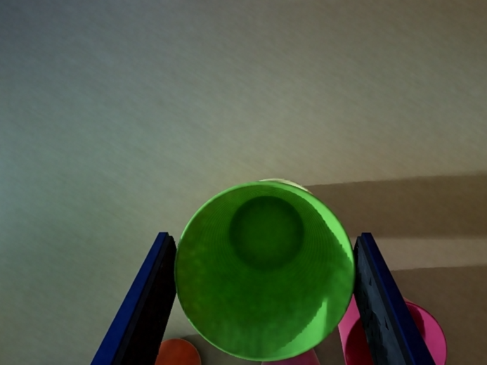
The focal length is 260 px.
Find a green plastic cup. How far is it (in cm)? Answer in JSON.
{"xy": [266, 280], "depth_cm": 17.1}
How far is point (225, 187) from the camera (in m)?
0.279
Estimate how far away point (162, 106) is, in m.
0.277
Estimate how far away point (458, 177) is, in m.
0.275
